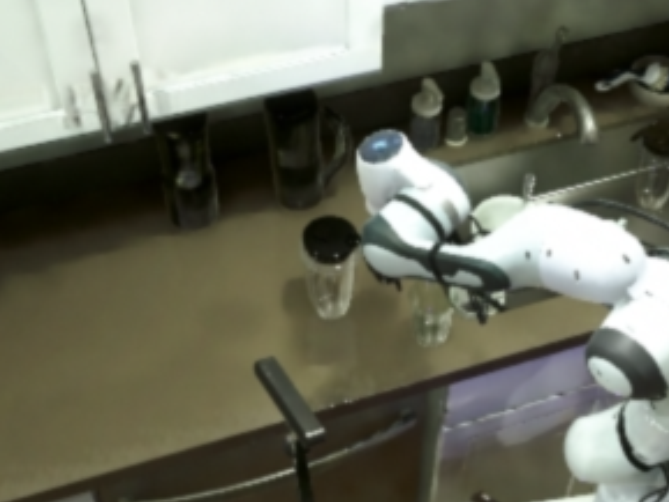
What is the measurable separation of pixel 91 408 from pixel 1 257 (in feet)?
1.311

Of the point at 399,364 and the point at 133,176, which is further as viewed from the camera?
the point at 133,176

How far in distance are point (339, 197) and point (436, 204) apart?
0.699m

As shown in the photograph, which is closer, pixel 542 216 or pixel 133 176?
pixel 542 216

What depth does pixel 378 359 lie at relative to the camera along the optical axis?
2.096m

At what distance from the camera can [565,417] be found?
7.829 feet

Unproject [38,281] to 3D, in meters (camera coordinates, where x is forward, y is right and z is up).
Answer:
(2.222, -0.549, -0.057)

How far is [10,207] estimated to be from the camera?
7.639 ft

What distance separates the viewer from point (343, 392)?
205.1 centimetres

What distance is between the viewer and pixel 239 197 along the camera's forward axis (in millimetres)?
2358

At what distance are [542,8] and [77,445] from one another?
1257 millimetres

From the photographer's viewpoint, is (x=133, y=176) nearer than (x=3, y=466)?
No

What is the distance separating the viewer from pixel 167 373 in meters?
2.081

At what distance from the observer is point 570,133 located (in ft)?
8.124

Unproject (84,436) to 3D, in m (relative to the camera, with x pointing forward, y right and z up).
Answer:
(1.999, -0.421, -0.313)

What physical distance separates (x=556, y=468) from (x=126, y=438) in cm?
101.9

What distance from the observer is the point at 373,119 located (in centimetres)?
247.5
